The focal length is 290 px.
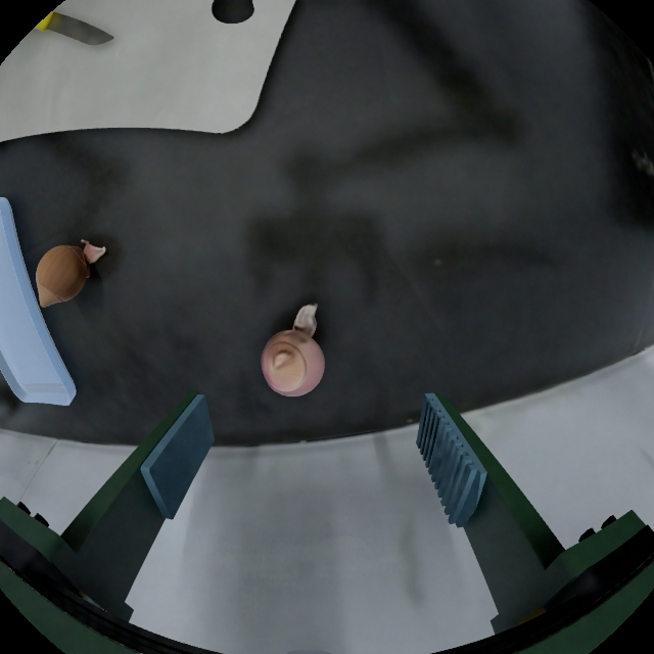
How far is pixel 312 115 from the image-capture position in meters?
0.115

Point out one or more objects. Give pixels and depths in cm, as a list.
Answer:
- small pink onion [285, 368]: 14.1 cm
- small orange brown onion [58, 281]: 11.1 cm

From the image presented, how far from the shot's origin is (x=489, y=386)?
7.77 inches

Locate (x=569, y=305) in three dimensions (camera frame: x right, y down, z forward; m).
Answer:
(0.186, -0.017, 0.166)

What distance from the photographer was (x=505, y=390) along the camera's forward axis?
0.659 ft

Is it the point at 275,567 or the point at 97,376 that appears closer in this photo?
the point at 275,567

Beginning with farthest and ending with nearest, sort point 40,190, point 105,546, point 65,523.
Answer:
point 65,523, point 40,190, point 105,546

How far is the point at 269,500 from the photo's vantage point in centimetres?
16.9

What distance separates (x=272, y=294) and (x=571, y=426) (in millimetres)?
245

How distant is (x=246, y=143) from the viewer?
12.0 cm

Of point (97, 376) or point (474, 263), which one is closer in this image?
point (474, 263)

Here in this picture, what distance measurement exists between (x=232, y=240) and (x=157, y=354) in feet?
0.320

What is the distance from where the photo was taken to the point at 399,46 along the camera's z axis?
0.311ft

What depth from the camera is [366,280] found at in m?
0.156

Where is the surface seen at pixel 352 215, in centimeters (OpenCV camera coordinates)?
(1.3, -5.7, 13.9)

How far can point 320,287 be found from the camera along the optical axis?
157 mm

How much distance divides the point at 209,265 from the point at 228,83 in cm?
9.9

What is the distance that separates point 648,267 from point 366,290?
0.961 ft
